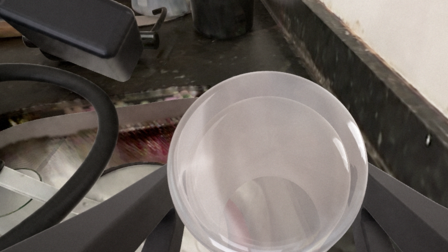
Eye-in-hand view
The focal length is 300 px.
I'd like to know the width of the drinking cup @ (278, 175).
46 millimeters
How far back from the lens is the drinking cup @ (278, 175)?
68 millimeters
